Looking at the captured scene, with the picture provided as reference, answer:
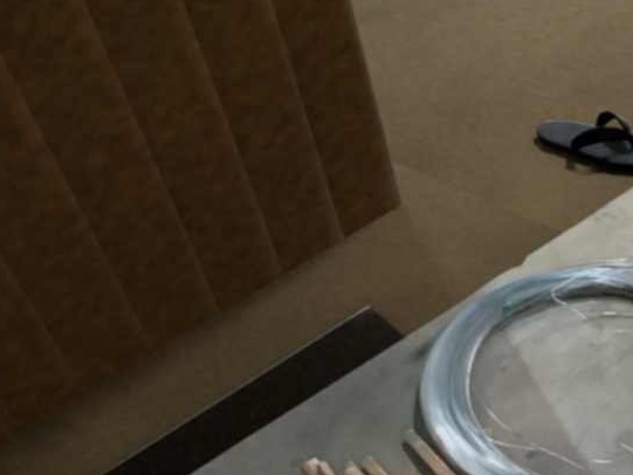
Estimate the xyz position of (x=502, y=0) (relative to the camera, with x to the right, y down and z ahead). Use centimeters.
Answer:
(49.6, -63.2, 235.5)

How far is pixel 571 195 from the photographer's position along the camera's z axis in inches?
64.80

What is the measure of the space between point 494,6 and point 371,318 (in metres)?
1.18

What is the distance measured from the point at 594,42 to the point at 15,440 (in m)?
1.51

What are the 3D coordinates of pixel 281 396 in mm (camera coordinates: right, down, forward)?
(-56, 253, 1422)

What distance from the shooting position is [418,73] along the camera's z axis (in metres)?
2.16

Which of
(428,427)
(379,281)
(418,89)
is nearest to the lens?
(428,427)

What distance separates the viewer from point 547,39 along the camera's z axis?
6.987 ft

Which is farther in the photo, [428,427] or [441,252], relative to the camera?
[441,252]

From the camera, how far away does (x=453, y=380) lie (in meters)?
1.11

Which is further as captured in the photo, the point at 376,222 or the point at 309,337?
the point at 376,222

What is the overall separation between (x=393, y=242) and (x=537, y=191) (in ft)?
0.95

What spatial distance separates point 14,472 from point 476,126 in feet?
3.74

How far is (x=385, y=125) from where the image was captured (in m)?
2.01

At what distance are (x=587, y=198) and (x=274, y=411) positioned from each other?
2.294 feet

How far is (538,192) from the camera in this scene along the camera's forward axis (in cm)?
167.9

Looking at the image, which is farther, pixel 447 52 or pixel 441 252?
pixel 447 52

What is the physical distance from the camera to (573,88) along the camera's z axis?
192.9 centimetres

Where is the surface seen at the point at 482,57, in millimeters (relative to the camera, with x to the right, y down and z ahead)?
(402, -435, 2139)

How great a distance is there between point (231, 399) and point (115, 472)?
8.30 inches

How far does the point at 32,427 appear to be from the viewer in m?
1.53

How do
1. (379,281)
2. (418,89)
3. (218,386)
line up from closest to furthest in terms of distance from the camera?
(218,386) → (379,281) → (418,89)

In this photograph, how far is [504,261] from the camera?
155.3cm
